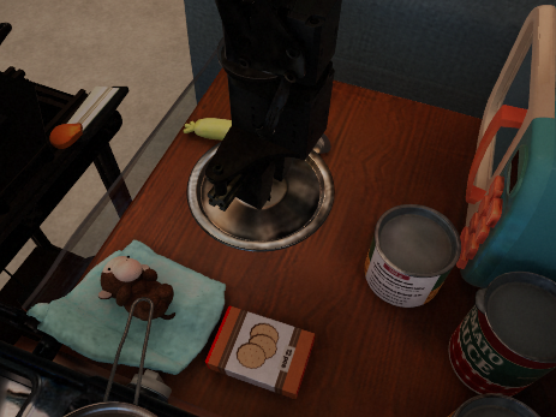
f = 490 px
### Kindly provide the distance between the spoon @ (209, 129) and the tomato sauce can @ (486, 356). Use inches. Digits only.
12.7

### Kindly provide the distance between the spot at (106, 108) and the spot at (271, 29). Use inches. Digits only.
15.2

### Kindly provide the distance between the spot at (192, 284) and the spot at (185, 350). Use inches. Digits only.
2.2

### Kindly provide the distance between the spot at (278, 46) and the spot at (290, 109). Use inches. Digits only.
1.6

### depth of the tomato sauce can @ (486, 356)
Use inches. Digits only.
12.9

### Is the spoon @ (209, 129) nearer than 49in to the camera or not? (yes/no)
yes

